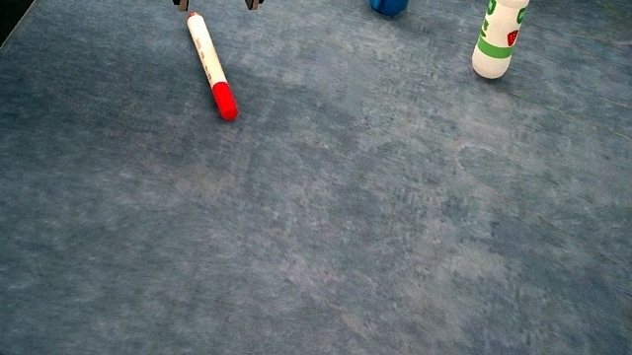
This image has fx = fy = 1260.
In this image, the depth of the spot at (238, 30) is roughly 123.1 cm.
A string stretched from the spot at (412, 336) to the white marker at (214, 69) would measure 32.9 cm.
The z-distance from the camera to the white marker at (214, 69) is 115.1 cm.
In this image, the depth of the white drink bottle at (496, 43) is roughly 121.7 cm.
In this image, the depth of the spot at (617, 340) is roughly 101.2 cm.
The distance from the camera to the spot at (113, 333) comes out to 92.0 cm.
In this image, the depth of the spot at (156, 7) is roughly 123.3 cm.
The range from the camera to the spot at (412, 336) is 97.3 cm.
